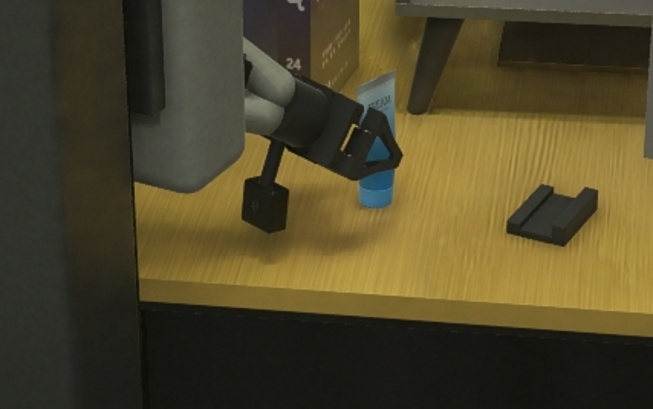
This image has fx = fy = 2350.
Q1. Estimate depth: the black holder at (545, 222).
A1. about 2.20 metres

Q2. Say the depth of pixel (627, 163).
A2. about 2.33 metres

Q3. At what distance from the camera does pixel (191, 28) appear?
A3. about 1.80 metres

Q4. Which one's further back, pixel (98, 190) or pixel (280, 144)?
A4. pixel (280, 144)

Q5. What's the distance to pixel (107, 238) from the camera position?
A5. about 1.81 metres

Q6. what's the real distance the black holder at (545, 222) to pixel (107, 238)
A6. about 0.54 metres

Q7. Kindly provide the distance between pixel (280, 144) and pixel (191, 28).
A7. about 0.34 metres

